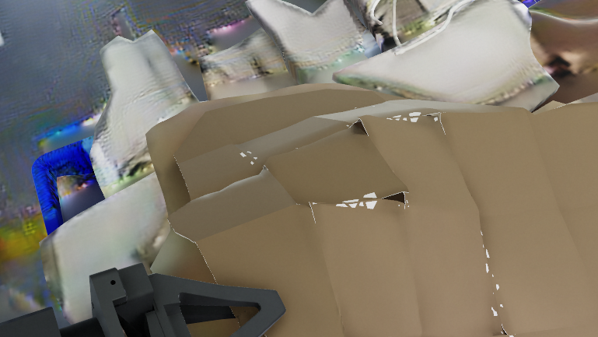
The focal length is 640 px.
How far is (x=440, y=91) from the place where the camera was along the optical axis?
737mm

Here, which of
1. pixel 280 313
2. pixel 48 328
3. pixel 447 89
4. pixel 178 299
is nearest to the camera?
pixel 48 328

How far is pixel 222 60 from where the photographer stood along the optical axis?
982 millimetres

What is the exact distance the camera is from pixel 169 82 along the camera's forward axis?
2.863 feet

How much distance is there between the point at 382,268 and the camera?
0.413 metres

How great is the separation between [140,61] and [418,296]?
0.604 metres

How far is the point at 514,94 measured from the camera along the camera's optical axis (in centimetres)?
73.4

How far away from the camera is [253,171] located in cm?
49.7

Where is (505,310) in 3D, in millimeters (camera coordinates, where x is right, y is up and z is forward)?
(148, -102, 466)

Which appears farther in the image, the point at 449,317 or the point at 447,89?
the point at 447,89

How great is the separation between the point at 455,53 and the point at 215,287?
0.519 metres

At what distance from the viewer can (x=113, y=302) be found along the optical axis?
304 mm

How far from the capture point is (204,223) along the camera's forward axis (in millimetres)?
420

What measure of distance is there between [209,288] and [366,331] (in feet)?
0.328

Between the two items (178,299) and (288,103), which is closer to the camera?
(178,299)

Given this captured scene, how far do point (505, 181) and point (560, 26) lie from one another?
17.76 inches

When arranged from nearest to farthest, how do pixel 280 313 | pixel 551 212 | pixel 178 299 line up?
pixel 178 299
pixel 280 313
pixel 551 212

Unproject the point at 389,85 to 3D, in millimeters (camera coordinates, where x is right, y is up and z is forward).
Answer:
(105, 97, 745)

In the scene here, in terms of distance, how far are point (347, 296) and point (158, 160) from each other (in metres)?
0.309

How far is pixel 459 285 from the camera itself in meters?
0.455

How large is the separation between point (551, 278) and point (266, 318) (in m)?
0.242

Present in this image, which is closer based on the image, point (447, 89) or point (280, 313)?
point (280, 313)

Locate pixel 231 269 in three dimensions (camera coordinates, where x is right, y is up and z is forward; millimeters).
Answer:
(-41, -61, 384)
